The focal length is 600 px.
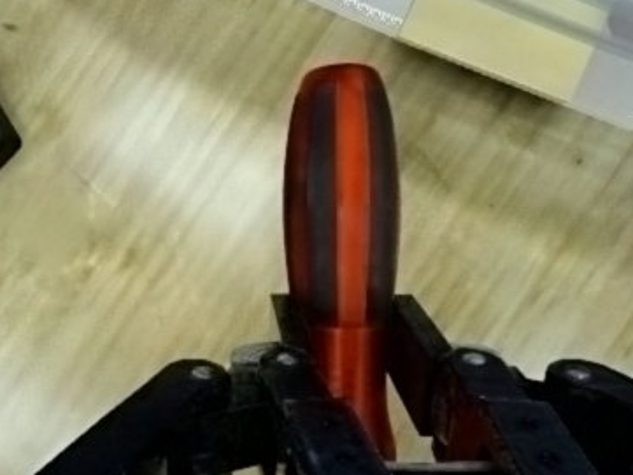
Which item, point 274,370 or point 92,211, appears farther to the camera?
point 92,211

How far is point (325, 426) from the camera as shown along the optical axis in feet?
0.32

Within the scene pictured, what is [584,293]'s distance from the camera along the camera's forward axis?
0.28 meters

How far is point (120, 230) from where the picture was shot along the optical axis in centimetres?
25.5

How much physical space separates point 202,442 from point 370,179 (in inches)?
3.06

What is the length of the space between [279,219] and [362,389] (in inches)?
4.72

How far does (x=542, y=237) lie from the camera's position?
0.929ft

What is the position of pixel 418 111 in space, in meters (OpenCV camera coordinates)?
(0.042, -0.056, 0.278)

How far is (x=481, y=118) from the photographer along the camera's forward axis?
0.28 m

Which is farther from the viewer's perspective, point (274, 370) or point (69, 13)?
point (69, 13)

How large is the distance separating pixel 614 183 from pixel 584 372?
7.26 inches

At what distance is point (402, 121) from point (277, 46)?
0.07 metres

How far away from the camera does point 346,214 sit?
15.6 cm

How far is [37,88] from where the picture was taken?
25.3 centimetres

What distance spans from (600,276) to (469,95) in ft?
0.32

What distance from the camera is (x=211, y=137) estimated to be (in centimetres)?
26.4

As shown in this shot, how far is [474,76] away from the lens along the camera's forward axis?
11.13 inches

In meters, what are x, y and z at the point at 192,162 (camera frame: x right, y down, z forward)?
(-0.057, -0.034, 0.262)

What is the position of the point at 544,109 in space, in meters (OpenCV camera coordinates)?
(0.096, -0.056, 0.286)

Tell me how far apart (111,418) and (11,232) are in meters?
0.18
